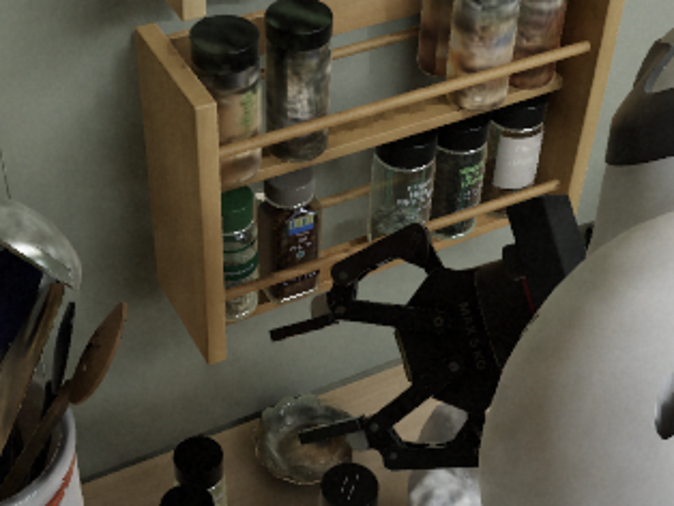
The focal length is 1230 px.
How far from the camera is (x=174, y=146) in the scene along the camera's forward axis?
79.0cm

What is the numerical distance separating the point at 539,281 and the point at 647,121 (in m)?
0.20

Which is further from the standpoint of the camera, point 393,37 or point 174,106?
point 393,37

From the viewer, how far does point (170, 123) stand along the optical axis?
0.78m

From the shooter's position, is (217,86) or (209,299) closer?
(217,86)

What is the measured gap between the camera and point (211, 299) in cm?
84.2

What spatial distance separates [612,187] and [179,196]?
459 mm

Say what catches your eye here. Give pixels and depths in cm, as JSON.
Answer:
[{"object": "wooden spice shelf", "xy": [593, 35], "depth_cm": 87.2}]

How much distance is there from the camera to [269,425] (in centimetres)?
106.7

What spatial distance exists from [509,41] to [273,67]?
0.573 feet

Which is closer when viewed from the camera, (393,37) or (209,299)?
(209,299)

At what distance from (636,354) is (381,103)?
0.58 m

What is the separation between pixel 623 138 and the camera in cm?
40.5

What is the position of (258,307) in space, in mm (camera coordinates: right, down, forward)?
(-59, 41, 918)

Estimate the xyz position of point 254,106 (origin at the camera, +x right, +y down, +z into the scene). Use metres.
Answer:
(-0.053, -0.093, 0.781)

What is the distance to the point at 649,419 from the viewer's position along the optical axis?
0.25 meters

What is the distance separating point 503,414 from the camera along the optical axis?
0.27 metres

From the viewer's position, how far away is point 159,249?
0.91m
